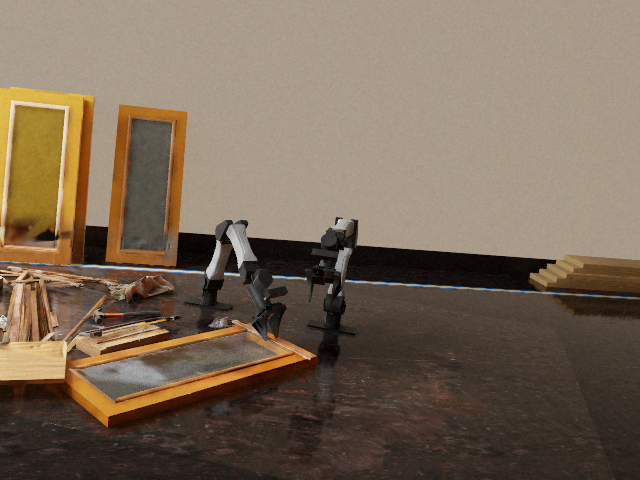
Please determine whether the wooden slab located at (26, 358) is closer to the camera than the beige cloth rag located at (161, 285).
yes

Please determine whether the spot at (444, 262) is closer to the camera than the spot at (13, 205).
no

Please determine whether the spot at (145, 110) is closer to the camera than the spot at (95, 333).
no

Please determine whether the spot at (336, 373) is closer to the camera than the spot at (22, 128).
yes

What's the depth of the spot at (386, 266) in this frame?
Around 3.8 m.

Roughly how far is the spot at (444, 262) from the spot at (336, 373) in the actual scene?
About 1.8 m.

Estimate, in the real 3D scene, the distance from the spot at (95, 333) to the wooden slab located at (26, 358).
That's roughly 0.3 m.

